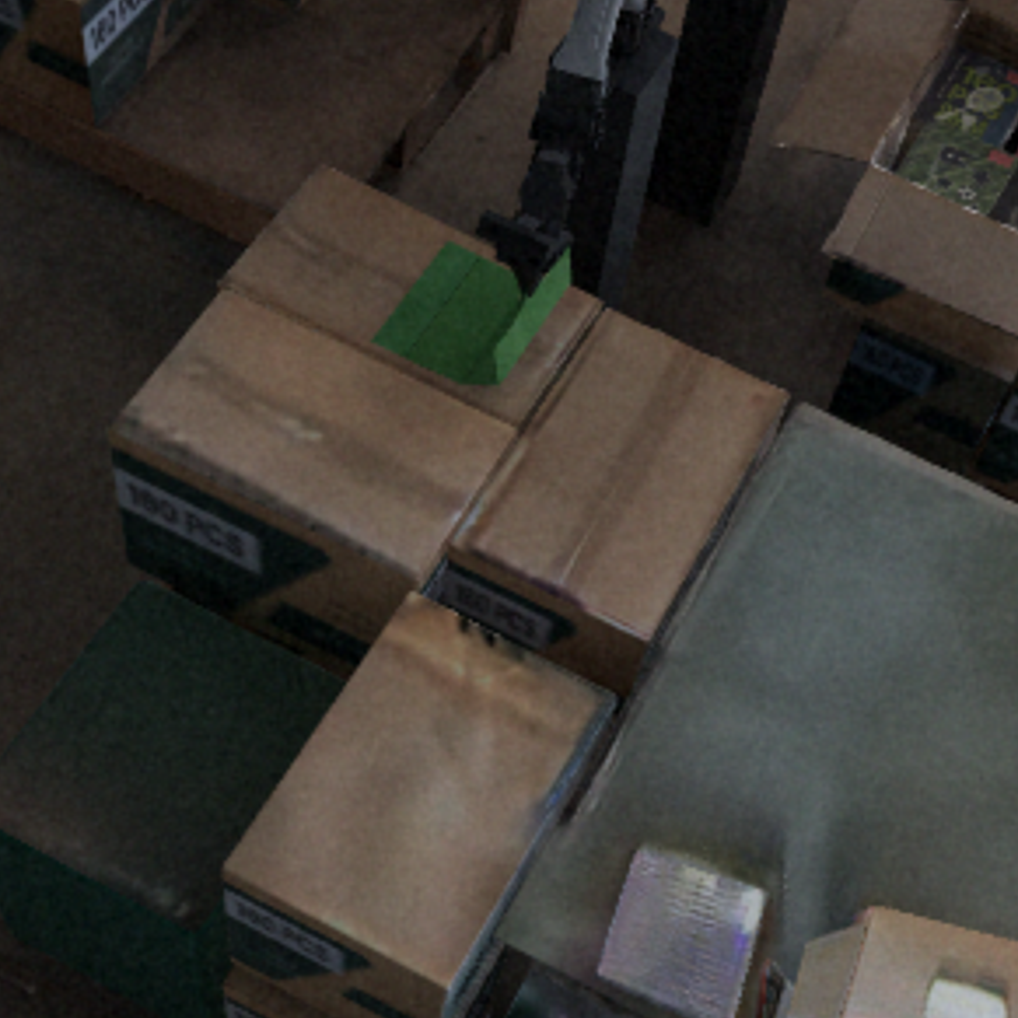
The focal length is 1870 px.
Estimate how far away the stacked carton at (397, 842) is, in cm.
224.1
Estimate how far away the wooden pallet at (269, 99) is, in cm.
363.2
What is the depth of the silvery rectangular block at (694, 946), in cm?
204.0
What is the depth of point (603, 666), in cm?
235.8
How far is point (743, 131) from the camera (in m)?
3.515
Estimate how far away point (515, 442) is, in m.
2.432
